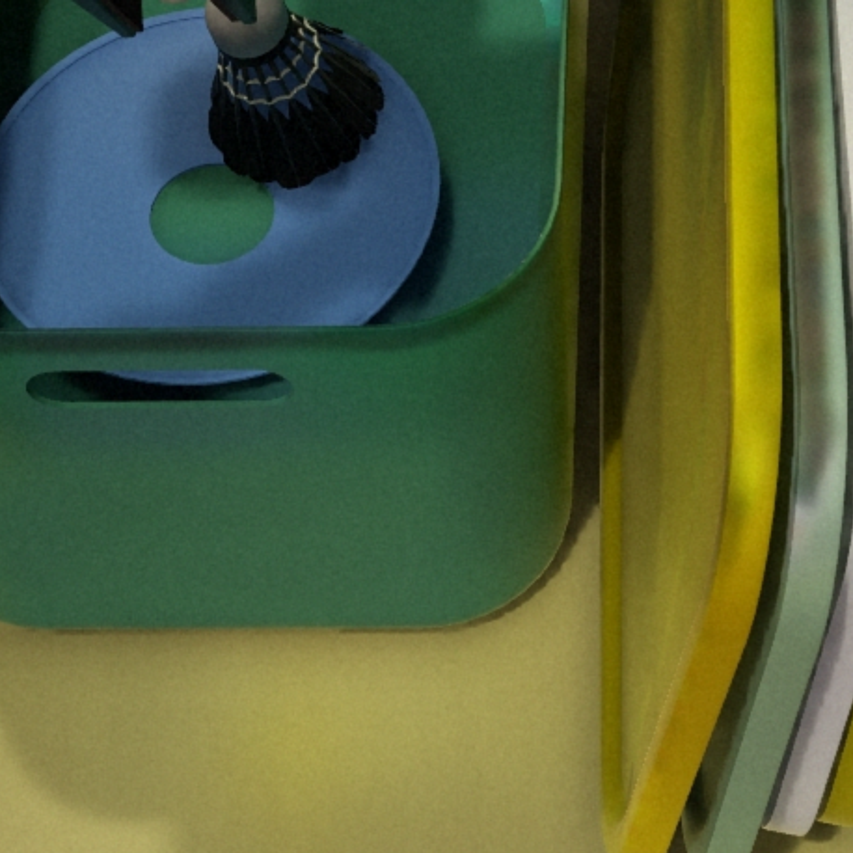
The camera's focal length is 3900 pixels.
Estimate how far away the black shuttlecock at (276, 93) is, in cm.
136.8
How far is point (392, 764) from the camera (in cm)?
121.6
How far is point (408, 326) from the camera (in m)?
1.06
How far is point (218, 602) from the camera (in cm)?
121.6
